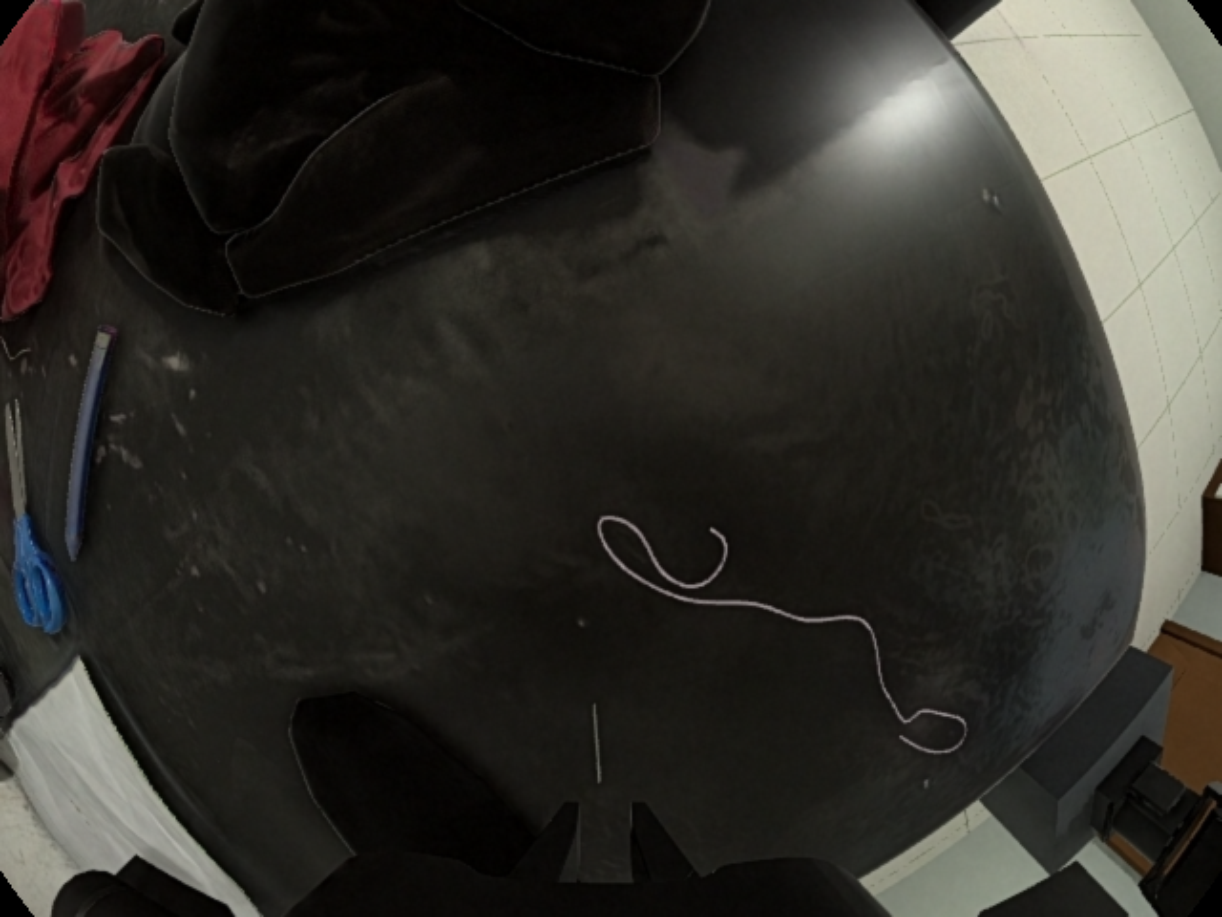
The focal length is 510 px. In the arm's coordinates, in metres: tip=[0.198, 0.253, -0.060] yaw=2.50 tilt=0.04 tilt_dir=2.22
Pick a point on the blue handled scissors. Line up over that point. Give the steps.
Blue handled scissors: at (56, 610)
Where the gripper would land: (602, 736)
Offset right in the picture ≈ -0.281 m
Offset up in the picture ≈ 0.020 m
Picture right, in the arm's axes = (cos(yaw), sin(yaw)) = (cos(2.50), sin(2.50)) = (-0.801, 0.598)
Picture up, in the arm's axes = (-sin(yaw), cos(yaw)) = (-0.598, -0.801)
Move = offset right × picture right + offset up × picture up = -0.281 × (-0.801, 0.598) + 0.020 × (-0.598, -0.801) = (0.213, -0.184) m
New position = tip + move = (0.198, 0.253) + (0.213, -0.184) = (0.411, 0.069) m
Length of the move = √(0.213² + (-0.184)²) = 0.281 m
Lined up before the move (within 0.02 m)? 0.281 ≥ 0.02, so no
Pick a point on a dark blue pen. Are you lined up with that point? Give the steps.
Dark blue pen: at (73, 533)
Where the gripper would land: (602, 736)
Offset right in the picture ≈ -0.244 m
Offset up in the picture ≈ 0.062 m
Picture right, in the arm's axes = (cos(yaw), sin(yaw)) = (cos(2.50), sin(2.50)) = (-0.801, 0.598)
Picture up, in the arm's axes = (-sin(yaw), cos(yaw)) = (-0.598, -0.801)
Move = offset right × picture right + offset up × picture up = -0.244 × (-0.801, 0.598) + 0.062 × (-0.598, -0.801) = (0.158, -0.196) m
New position = tip + move = (0.198, 0.253) + (0.158, -0.196) = (0.356, 0.057) m
Length of the move = √(0.158² + (-0.196)²) = 0.252 m
Lined up (within 0.02 m)? 0.252 ≥ 0.02, so no
